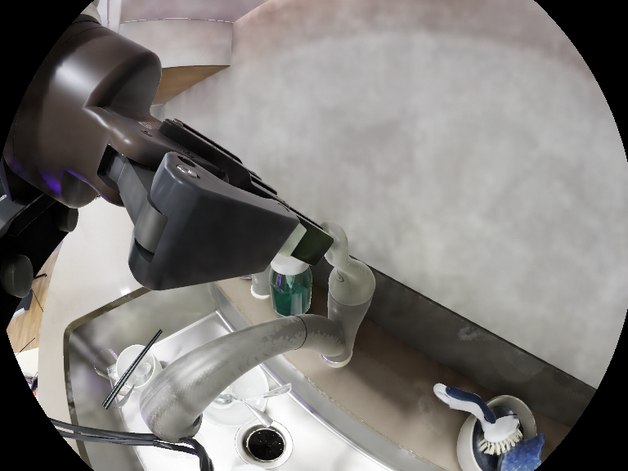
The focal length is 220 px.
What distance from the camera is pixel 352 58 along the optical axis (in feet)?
0.715

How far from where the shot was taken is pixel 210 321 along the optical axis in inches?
20.81

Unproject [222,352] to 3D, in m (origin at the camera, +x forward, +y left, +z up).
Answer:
(0.113, 0.055, -0.071)

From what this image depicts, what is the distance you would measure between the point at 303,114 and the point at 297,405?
542 mm

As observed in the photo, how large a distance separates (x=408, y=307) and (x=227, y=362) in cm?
26.4

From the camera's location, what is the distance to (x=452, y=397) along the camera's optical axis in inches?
7.36

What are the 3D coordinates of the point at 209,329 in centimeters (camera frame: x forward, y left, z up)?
(51.0, 27.7, -24.9)

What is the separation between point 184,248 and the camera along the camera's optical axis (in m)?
0.041

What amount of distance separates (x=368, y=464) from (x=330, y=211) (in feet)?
1.586

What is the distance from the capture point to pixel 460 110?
0.165m

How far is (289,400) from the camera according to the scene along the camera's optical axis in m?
0.374

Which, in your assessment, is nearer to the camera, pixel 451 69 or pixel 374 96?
pixel 451 69

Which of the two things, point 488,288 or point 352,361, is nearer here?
point 488,288

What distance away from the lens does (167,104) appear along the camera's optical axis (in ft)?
2.881

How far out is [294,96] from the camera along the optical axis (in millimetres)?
308

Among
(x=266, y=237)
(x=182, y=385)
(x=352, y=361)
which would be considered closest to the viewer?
(x=266, y=237)

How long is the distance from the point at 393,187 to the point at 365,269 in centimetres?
11.6
